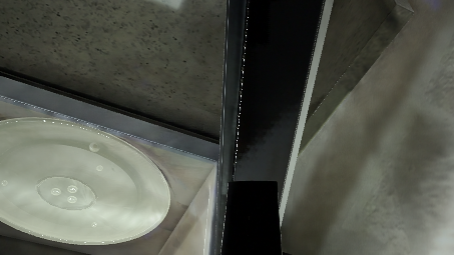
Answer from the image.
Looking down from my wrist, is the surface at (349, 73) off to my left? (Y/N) N
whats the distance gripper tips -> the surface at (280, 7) 6.0 cm away.
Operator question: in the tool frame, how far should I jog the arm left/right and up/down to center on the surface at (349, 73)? It's 8.3 cm right and 4.5 cm down.
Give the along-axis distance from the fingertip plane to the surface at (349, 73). Close to 25.5 cm.
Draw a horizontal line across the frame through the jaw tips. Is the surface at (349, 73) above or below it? The surface at (349, 73) appears above the jaw tips in the frame.
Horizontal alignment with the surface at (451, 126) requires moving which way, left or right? Should be right.
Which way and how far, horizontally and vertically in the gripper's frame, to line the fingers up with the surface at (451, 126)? You'd move 11.9 cm right and 3.9 cm down.
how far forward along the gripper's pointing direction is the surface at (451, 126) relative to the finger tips Close to 13.4 cm.
